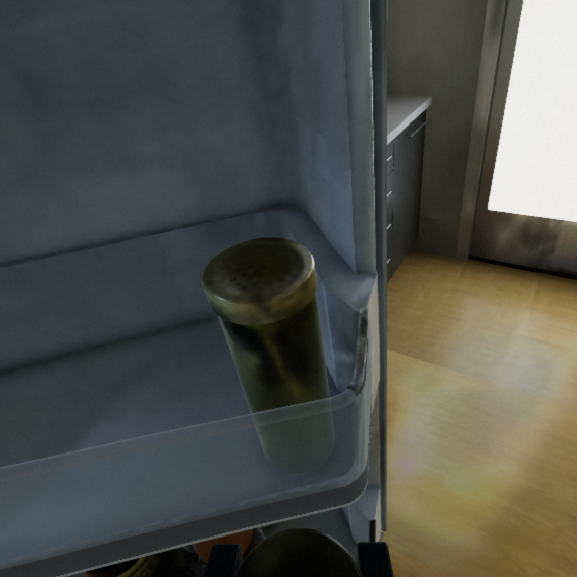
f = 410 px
From the viewpoint of this photo, the surface at (x=100, y=61) is 27 cm away.
The straight-line distance between the surface at (x=40, y=91) and the surface at (x=269, y=315) is 22 cm.
The surface at (x=269, y=315) lies at roughly 17 cm from the camera.
From the lens, the surface at (x=81, y=63) is about 27 cm away.
The z-distance from the camera to the surface at (x=32, y=338) is 37 cm.
Along the camera's viewing axis, the surface at (x=40, y=91) is 27 cm out.
The surface at (x=118, y=105) has a depth from the camera of 29 cm.
